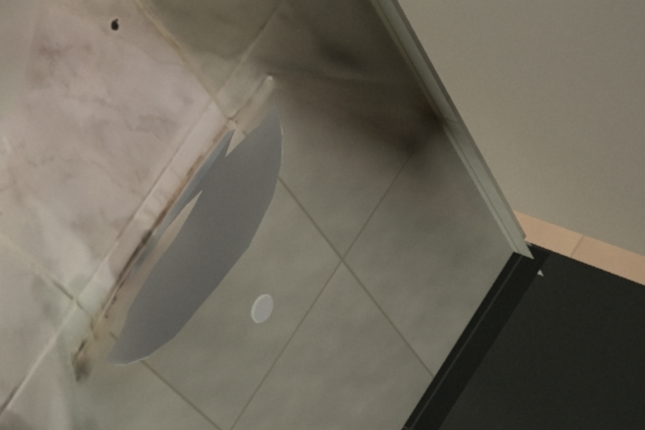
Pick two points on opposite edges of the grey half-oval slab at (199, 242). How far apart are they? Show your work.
Real size: about 38.5 cm
Edge pixels: (113, 364), (281, 126)
Size in pixels = sqrt((281 - 113)^2 + (364 - 126)^2) = 291 px
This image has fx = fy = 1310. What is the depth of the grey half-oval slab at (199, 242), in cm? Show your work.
Depth = focal length * real size / size in pixels = 1310 * 38.5 / 291 = 173.3 cm
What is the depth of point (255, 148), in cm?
170.4
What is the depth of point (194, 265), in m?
1.694
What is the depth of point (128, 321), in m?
1.645
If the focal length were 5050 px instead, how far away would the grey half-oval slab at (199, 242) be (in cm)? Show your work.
Depth = focal length * real size / size in pixels = 5050 * 38.5 / 291 = 668.1 cm
